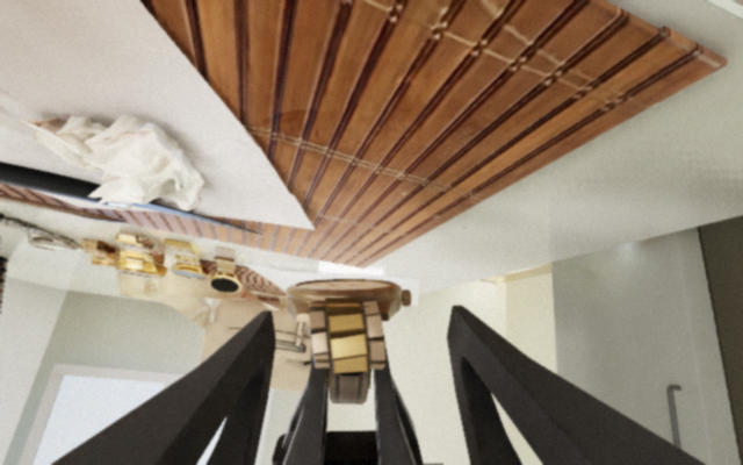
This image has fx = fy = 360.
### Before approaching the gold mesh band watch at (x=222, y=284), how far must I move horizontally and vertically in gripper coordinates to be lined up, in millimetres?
Left 185 millimetres, down 218 millimetres.

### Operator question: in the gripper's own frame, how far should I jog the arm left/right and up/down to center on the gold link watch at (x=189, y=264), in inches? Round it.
Left 8 inches, down 7 inches.

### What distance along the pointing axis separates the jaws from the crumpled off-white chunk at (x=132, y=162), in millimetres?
Approximately 54 millimetres.

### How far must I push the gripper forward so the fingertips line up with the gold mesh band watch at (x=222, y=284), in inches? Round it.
Approximately 12 inches.

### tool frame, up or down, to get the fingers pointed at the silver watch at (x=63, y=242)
Down.

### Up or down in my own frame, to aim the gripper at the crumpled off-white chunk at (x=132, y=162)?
Up.

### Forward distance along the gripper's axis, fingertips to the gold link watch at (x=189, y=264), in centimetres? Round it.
Approximately 28 centimetres.

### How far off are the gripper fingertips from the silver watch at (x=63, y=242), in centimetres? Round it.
Approximately 43 centimetres.

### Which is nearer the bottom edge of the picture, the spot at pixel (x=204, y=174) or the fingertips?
The fingertips.

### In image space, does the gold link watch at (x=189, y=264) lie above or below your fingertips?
Above.

